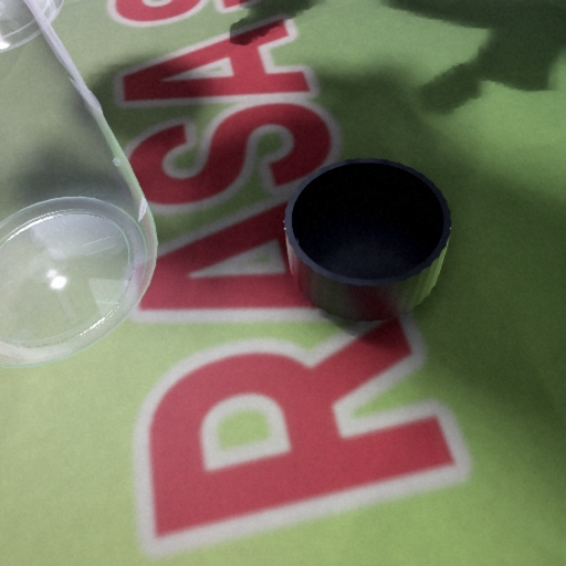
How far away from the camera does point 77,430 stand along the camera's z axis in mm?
125

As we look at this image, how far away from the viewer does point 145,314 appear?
0.461ft

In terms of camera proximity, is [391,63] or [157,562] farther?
[391,63]

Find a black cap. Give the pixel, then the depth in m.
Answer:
[399,223], 0.147 m

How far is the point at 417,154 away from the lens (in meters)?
0.164

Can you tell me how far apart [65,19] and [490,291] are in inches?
8.14

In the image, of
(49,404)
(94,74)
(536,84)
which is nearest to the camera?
(49,404)

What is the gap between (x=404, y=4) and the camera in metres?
0.209

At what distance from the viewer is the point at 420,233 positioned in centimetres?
14.4

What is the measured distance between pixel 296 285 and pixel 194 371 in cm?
3.5

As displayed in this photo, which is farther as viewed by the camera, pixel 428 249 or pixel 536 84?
pixel 536 84

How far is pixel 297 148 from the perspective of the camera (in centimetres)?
17.0

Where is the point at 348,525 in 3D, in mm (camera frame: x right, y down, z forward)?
(14, 50, 108)

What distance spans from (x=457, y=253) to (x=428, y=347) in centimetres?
3.0

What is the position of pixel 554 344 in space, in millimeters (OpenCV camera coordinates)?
(65, 15, 126)

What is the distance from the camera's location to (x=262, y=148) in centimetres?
17.1

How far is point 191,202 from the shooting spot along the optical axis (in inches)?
6.34

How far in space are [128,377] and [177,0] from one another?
0.568ft
